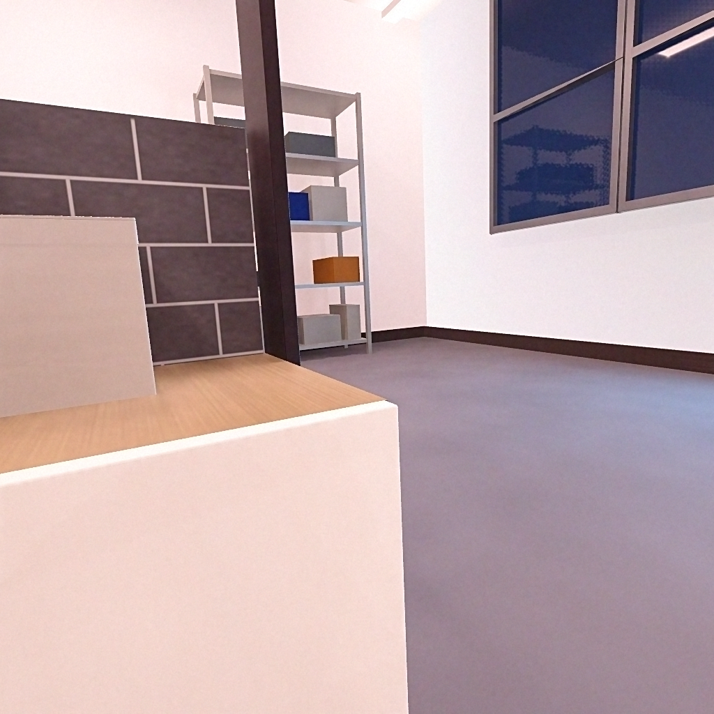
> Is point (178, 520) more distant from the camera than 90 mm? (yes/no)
yes
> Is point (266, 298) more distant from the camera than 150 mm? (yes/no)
yes
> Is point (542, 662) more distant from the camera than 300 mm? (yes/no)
yes
